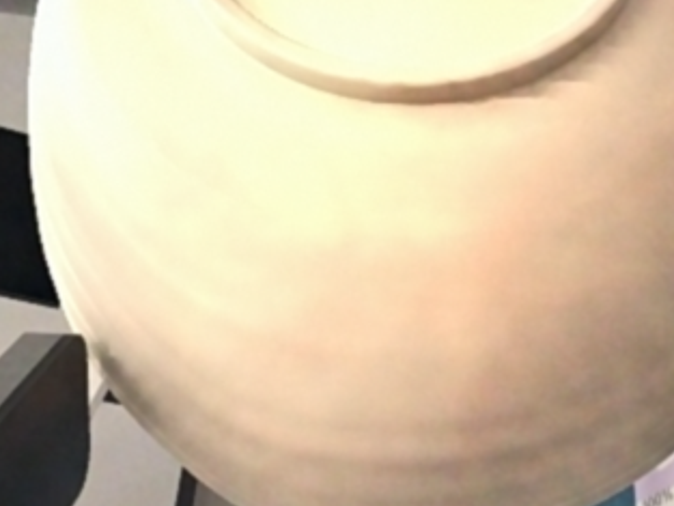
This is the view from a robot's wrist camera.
**Question:** Estimate the camera's range to the point at [423, 408]. Measure in centimetres.
**Answer:** The z-distance from the camera to the point at [423, 408] is 12.1 centimetres.

**Question:** the camera and the point at [664, 265] more than 20 centimetres apart? True or false?
**Answer:** false

**Question:** What's the depth of the point at [151, 78] in this frame? Measure in centimetres.
**Answer:** The range from the camera to the point at [151, 78] is 11.8 centimetres.

**Question:** The point at [343, 209] — depth? Measure in centimetres.
**Answer:** Measured from the camera, the point at [343, 209] is 11.1 centimetres away.

**Question:** What distance separates the point at [660, 87] from the camera? Measure in centimetres.
**Answer:** Measured from the camera, the point at [660, 87] is 11.5 centimetres away.

**Question:** The point at [255, 9] — depth? Measure in centimetres.
**Answer:** The point at [255, 9] appears at a camera distance of 11.8 centimetres.

